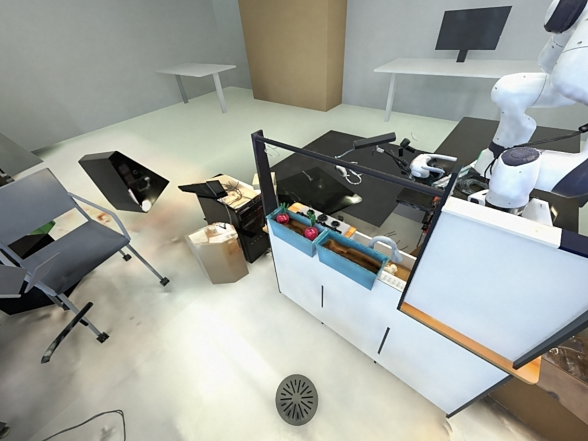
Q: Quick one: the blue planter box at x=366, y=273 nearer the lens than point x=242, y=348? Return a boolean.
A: True
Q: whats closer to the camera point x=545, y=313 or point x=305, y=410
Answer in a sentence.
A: Point x=545, y=313 sits closer.
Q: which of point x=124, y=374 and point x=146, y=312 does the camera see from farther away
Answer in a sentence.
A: I think point x=146, y=312.
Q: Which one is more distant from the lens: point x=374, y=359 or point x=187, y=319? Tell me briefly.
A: Farther: point x=187, y=319
